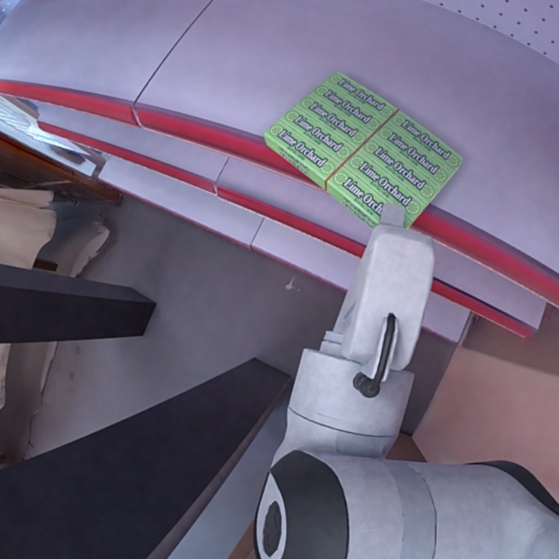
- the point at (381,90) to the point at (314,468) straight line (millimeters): 339
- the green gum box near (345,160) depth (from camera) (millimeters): 272
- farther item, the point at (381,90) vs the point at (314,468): point at (381,90)
